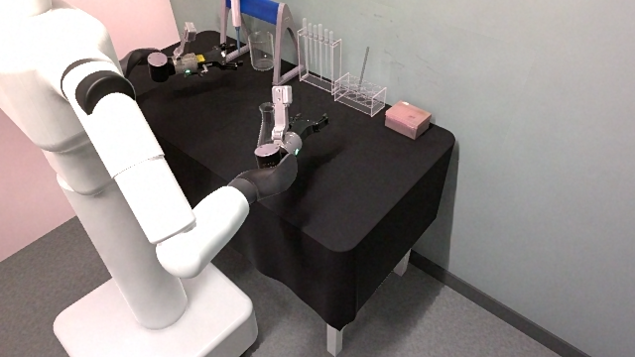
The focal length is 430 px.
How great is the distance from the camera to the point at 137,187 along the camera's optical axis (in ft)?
2.23

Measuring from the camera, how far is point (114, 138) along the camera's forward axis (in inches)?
26.31

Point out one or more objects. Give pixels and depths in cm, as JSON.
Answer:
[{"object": "low test tube rack", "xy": [373, 106], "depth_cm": 139.0}, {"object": "clear glass beaker", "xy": [260, 45], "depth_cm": 155.7}, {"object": "tall clear rack", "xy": [314, 81], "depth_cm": 155.4}, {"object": "pink pipette tip box", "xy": [405, 115], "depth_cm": 132.4}]

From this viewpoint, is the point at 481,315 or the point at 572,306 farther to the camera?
the point at 481,315

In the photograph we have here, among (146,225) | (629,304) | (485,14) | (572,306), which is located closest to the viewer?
(146,225)

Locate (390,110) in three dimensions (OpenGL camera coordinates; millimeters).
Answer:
(228, 212, -1344)

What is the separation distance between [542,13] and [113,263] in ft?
4.05

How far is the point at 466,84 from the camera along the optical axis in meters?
1.23

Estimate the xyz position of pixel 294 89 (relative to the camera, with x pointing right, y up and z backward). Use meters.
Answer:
(-0.083, 0.318, -1.539)

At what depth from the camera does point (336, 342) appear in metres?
1.51

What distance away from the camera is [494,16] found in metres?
1.07

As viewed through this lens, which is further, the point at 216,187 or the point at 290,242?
the point at 216,187

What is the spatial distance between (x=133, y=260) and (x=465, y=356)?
1207 mm

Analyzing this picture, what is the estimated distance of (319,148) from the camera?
1.30m

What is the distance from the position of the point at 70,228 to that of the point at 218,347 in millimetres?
1128

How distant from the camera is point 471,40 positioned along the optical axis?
114.6 centimetres

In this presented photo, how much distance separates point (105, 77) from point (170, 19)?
156.3cm

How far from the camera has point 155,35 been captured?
2025 mm
